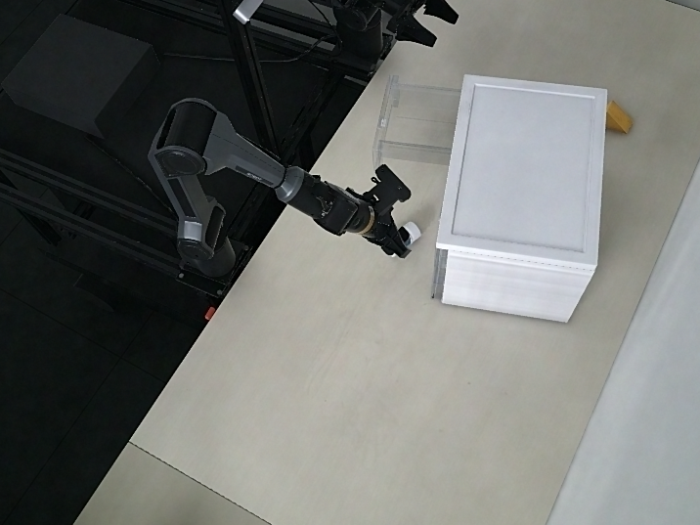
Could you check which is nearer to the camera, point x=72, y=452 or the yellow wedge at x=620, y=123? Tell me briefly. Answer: Looks like the yellow wedge at x=620, y=123.
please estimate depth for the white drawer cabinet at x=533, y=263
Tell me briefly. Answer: The white drawer cabinet at x=533, y=263 sits about 1.14 m away.
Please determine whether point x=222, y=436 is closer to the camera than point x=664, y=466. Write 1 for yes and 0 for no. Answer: 0
